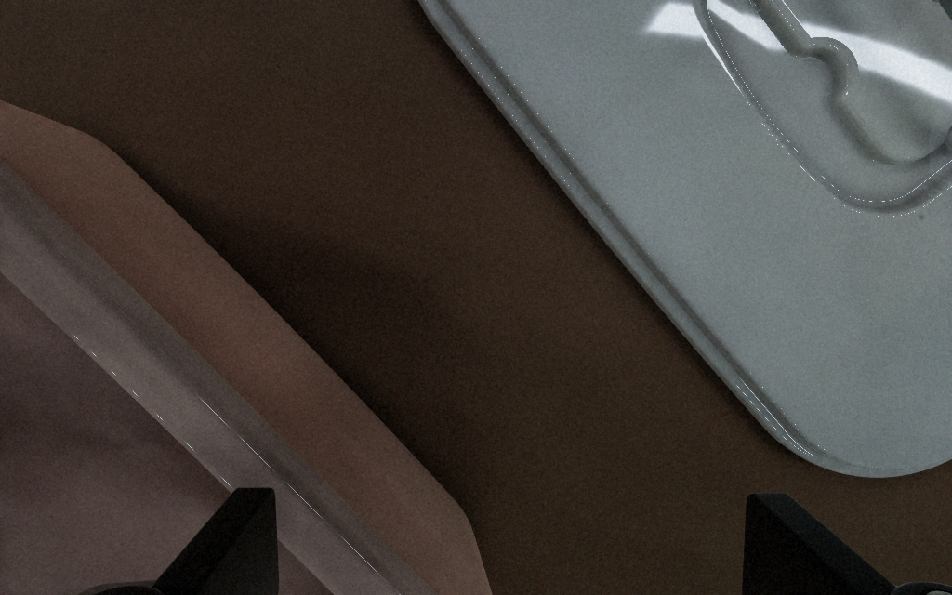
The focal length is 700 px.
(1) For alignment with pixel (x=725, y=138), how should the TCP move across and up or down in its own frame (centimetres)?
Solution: It's 8.5 centimetres to the right and 8.7 centimetres up in the gripper's frame.
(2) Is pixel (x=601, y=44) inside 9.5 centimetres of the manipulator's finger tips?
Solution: no
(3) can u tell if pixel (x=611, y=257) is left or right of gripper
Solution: From what I can see, right.
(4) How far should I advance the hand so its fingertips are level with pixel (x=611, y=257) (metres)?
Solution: About 0.150 metres.
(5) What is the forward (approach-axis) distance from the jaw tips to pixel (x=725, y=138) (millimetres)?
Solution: Roughly 126 millimetres.
